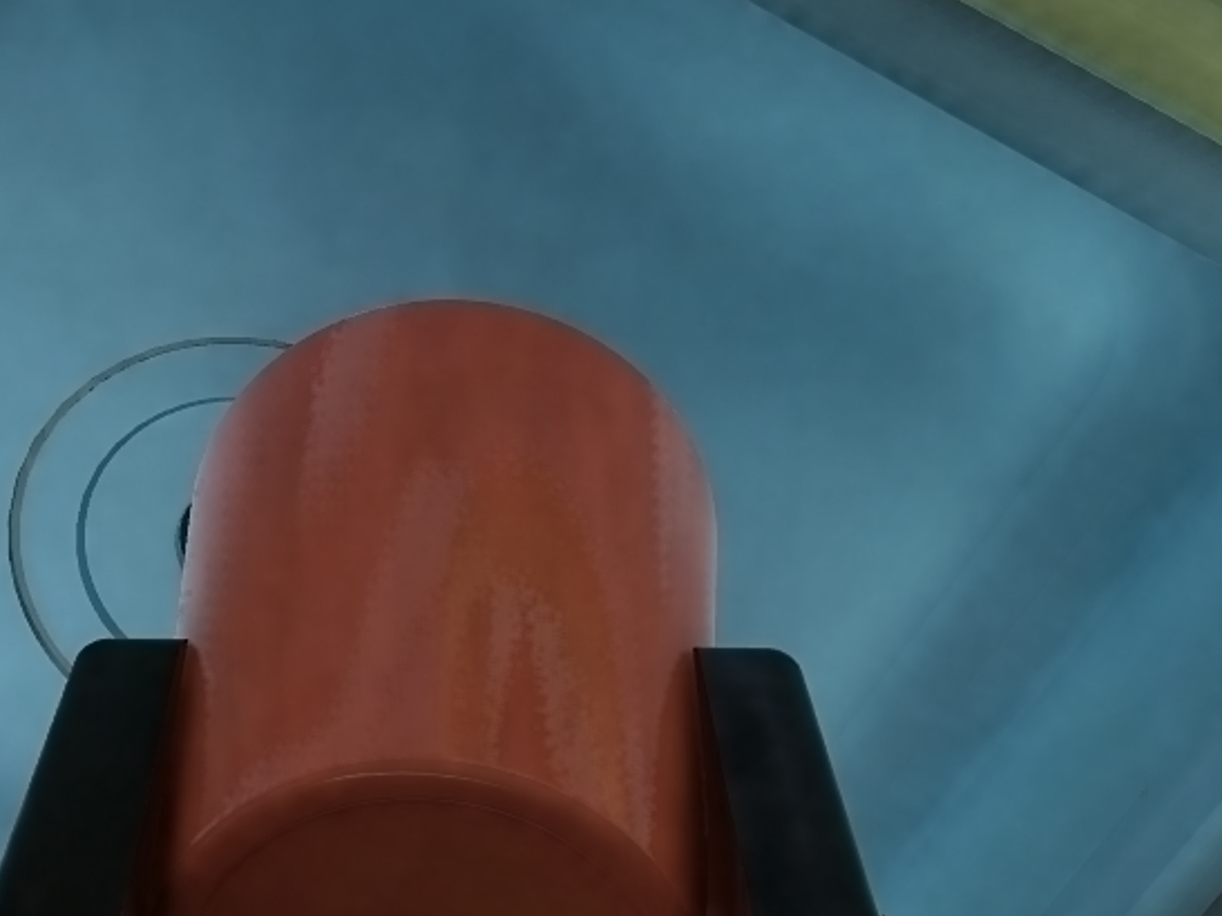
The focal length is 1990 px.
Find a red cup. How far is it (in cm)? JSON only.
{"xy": [376, 671], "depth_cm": 10.9}
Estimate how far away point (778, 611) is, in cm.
25.0
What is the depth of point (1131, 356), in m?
0.234
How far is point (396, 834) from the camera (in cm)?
10.4
